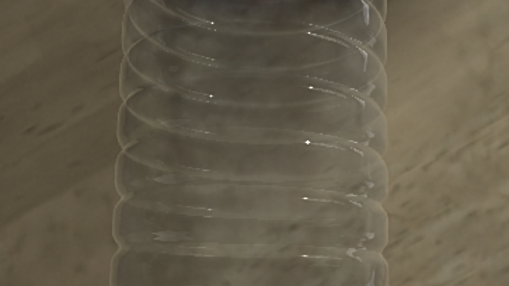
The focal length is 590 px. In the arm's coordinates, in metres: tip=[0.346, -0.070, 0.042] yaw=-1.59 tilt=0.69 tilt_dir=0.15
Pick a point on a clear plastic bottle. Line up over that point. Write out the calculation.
Clear plastic bottle: pixel (271, 275)
Where the gripper would land: (306, 262)
Offset right in the image: about -0.006 m
Offset up in the image: about -0.003 m
Image right, in the arm's axes = (cos(yaw), sin(yaw)) = (cos(-1.59), sin(-1.59)) = (-0.019, -1.000)
Image up, in the arm's axes = (-sin(yaw), cos(yaw)) = (1.000, -0.019)
Move = offset right * image right + offset up * image up = -0.006 * (-0.019, -1.000) + (-0.003) * (1.000, -0.019) = (-0.003, 0.006) m
Goal = tip + move = (0.346, -0.070) + (-0.003, 0.006) = (0.343, -0.064) m
Distance to move = sqrt((-0.003)^2 + 0.006^2) = 0.007 m
Lined up to begin with (within 0.02 m)? 0.007 < 0.02, so yes
